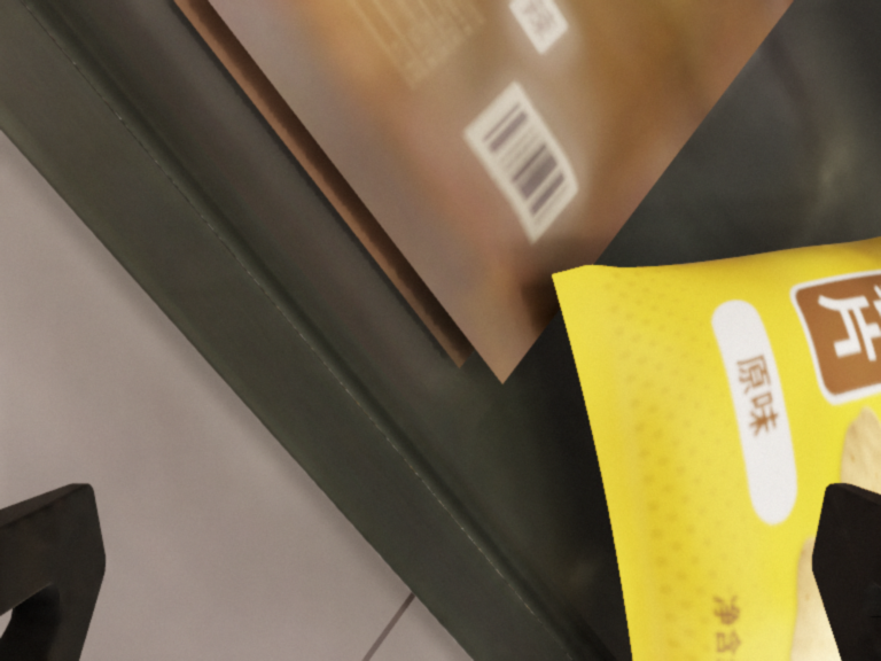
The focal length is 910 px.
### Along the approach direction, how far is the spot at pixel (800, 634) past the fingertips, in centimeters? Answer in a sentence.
Along the tool axis, the spot at pixel (800, 634) sits beyond the tool tip by 9.9 cm.

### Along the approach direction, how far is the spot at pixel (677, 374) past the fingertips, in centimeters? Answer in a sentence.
Along the tool axis, the spot at pixel (677, 374) sits beyond the tool tip by 12.4 cm.

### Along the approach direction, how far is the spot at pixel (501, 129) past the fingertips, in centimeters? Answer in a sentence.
Along the tool axis, the spot at pixel (501, 129) sits beyond the tool tip by 15.4 cm.

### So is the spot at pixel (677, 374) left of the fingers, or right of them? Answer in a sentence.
Relative to my fingers, the spot at pixel (677, 374) is on my right.

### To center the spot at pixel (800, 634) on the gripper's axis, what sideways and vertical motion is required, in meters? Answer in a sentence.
The sideways and vertical offset from the gripper's axis to the spot at pixel (800, 634) is 0.101 m right and 0.109 m down.

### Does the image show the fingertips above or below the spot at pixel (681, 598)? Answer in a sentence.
The fingertips appear above the spot at pixel (681, 598) in the image.

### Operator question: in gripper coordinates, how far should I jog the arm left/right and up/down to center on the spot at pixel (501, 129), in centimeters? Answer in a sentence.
Aligning the claw with the spot at pixel (501, 129) in the gripper frame takes 1.5 cm right and 2.4 cm up.

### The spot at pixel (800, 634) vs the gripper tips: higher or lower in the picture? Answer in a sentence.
The spot at pixel (800, 634) is lower in the picture.

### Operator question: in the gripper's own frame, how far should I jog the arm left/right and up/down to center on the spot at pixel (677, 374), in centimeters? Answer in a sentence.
Aligning the claw with the spot at pixel (677, 374) in the gripper frame takes 6.4 cm right and 3.9 cm down.

